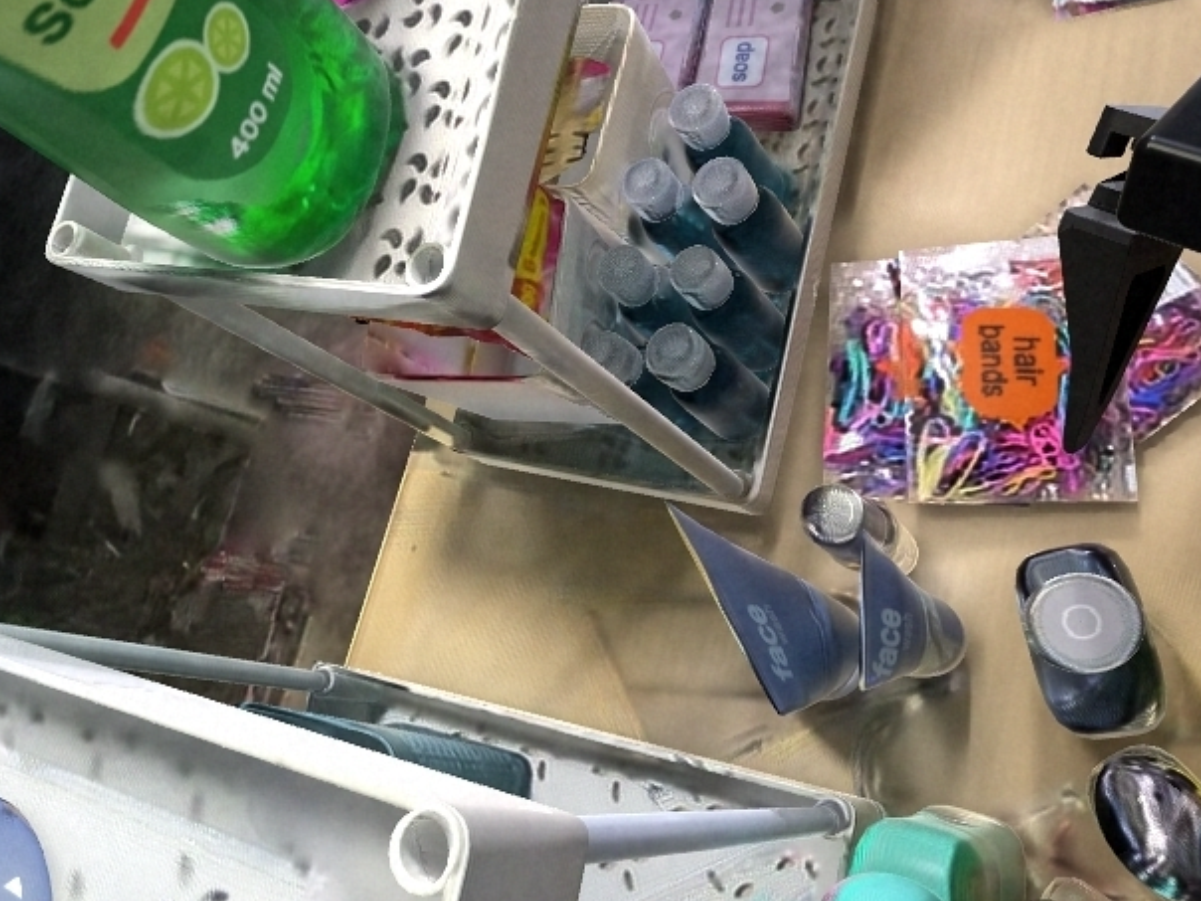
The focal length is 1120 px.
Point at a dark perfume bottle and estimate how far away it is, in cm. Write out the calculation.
Pixel: (1092, 613)
Opposite edges: (1063, 547), (1118, 737)
Size in pixels = sqrt((1118 - 1063)^2 + (737 - 547)^2) = 198 px
Physical size: about 6.4 cm
Depth = focal length * physical size / size in pixels = 1120 * 6.4 / 198 = 36.2 cm
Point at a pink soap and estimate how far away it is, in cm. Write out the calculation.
Pixel: (746, 66)
Opposite edges: (703, 50), (808, 60)
Size in pixels = sqrt((808 - 703)^2 + (60 - 50)^2) = 105 px
Physical size: about 5.4 cm
Depth = focal length * physical size / size in pixels = 1120 * 5.4 / 105 = 57.6 cm
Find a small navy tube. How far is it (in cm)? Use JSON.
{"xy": [919, 637], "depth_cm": 40.4}
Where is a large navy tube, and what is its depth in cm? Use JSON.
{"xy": [812, 669], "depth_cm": 39.3}
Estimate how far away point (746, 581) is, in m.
0.394
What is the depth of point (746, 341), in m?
0.496
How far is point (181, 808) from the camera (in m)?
0.274
